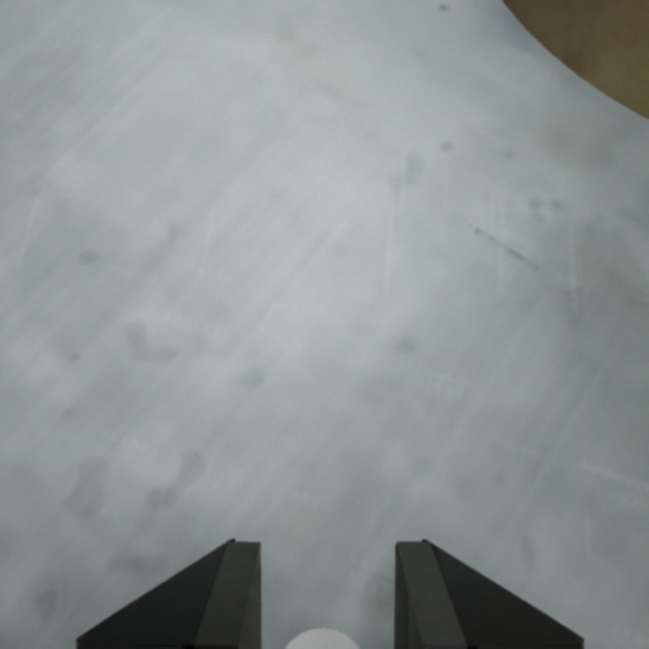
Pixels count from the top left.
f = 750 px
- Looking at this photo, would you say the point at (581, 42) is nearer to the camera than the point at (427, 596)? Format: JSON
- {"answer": false}
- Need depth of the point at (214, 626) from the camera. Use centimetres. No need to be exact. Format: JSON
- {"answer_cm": 11}
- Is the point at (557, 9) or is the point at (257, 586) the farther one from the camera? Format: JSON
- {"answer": "point at (557, 9)"}
